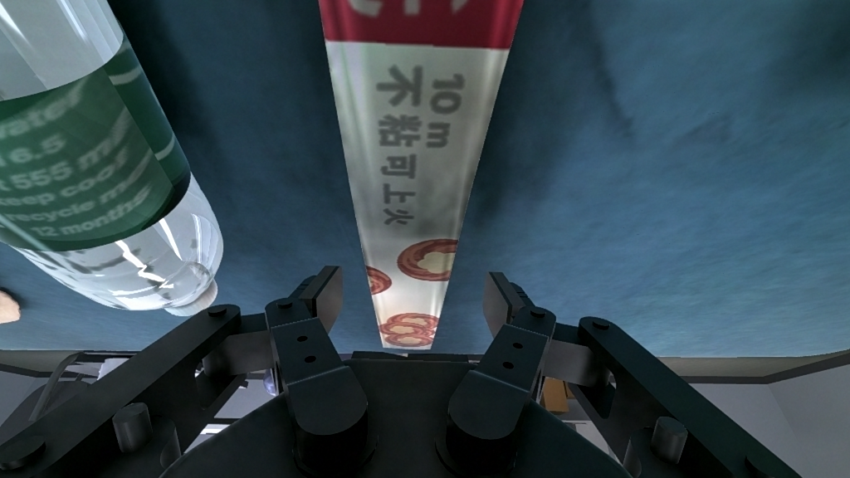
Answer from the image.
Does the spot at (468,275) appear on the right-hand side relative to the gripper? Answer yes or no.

Yes.

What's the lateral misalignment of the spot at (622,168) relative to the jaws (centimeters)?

Right: 10.0 centimeters.

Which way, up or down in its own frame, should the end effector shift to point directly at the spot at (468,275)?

Down.

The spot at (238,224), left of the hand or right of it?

Left.

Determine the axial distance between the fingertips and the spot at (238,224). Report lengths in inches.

2.1 inches.

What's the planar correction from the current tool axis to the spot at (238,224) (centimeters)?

Left: 10.9 centimeters, up: 1.9 centimeters.

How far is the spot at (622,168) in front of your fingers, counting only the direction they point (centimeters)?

1.3 centimeters.

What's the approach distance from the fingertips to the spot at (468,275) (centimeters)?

8.6 centimeters.

